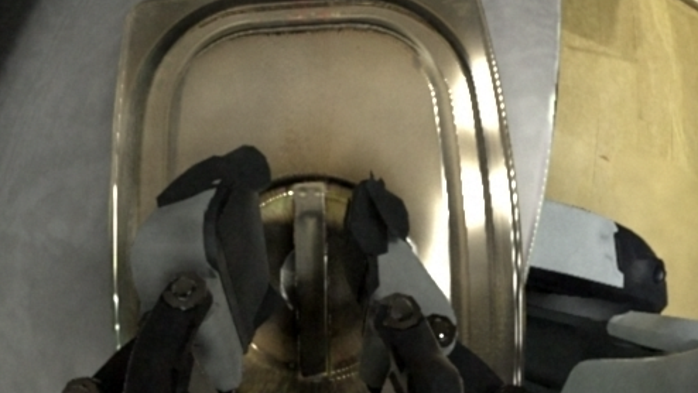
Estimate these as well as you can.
Left or right of the claw is the surface at (99, 136)?
left
Would the surface at (36, 82) remain out ahead of the end effector after it moves 10 cm forward?
No.
The surface at (530, 58) closer than 6.7 cm to the fingertips?
No.
How far does the hand need to go straight ahead to be even with the surface at (99, 136)? (in centimetres) Roughly is fine.
6
In this wrist-cam shot, is the surface at (36, 82) on the left or the right side of the fingers?
left
